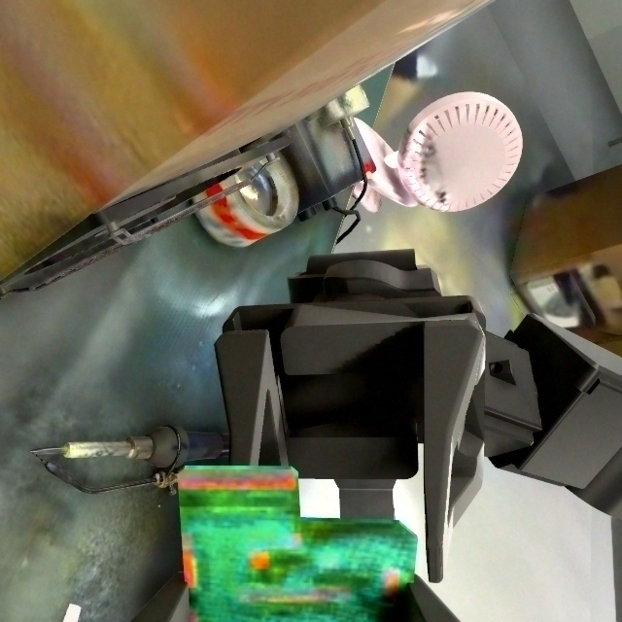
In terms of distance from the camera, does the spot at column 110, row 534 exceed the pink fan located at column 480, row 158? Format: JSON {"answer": false}
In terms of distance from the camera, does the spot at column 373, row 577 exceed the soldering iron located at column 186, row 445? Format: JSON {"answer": false}
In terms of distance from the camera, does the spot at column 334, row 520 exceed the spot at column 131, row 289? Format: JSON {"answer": false}
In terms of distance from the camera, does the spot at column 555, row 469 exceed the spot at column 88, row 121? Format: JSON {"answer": true}
